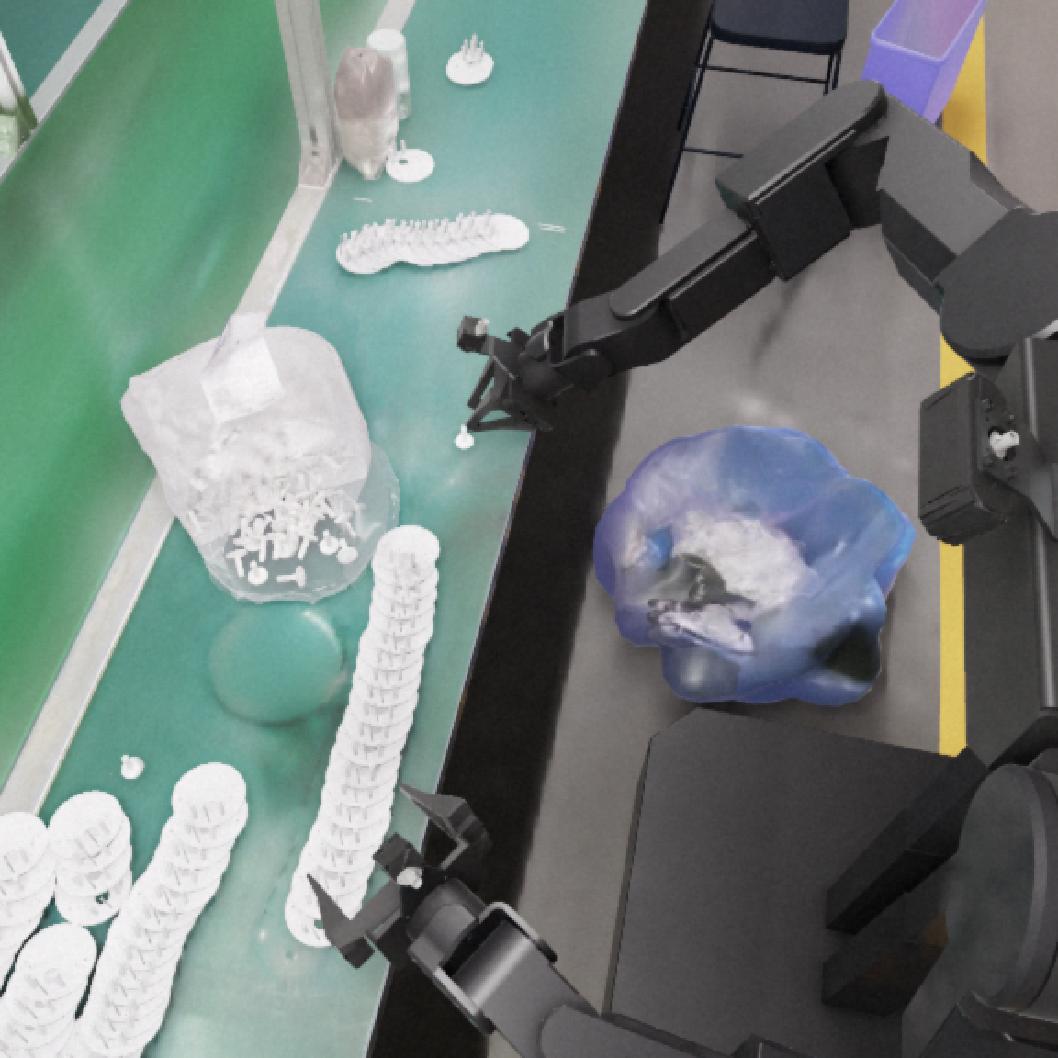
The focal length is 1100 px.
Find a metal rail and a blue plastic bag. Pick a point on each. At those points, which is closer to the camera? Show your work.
Metal rail: pixel (92, 658), depth ≈ 109.0 cm
Blue plastic bag: pixel (777, 599), depth ≈ 178.3 cm
Comparison: 109.0 < 178.3
Answer: metal rail
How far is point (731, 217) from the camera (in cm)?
104.4
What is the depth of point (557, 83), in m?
1.60
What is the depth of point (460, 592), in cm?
113.9
